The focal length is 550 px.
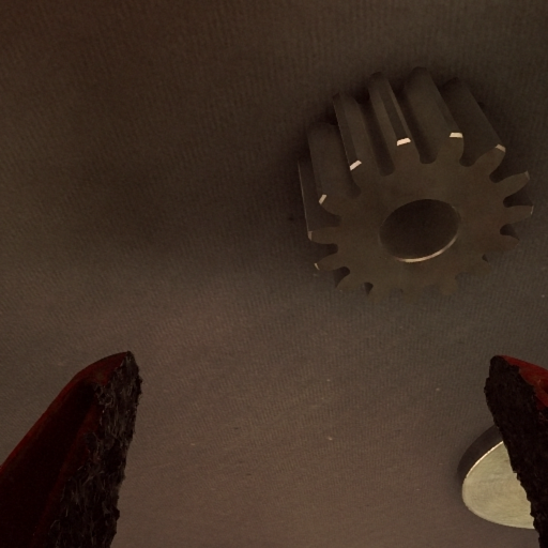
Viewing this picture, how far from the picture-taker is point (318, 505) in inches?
10.28

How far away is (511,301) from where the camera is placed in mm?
160

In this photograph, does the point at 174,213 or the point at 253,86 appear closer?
the point at 253,86

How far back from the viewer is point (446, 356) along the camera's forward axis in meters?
0.179

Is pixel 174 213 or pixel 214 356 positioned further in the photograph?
pixel 214 356

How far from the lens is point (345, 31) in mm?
102

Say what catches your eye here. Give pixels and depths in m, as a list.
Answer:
- metal gear [417,183]: 0.097 m

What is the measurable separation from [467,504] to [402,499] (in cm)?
2.9

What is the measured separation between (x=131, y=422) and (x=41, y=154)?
6.2 centimetres

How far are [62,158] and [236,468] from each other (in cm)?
15.5

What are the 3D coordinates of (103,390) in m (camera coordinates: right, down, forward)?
(-0.023, 0.016, 0.075)

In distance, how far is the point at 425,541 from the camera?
11.99 inches

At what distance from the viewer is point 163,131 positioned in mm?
115

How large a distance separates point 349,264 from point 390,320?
0.194 feet

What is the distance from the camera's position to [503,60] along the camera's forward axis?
108mm

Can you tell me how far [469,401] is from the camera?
0.656 feet

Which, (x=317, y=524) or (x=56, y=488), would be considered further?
(x=317, y=524)

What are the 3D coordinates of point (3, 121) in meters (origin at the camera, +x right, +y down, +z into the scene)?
(-0.055, -0.031, 0.111)
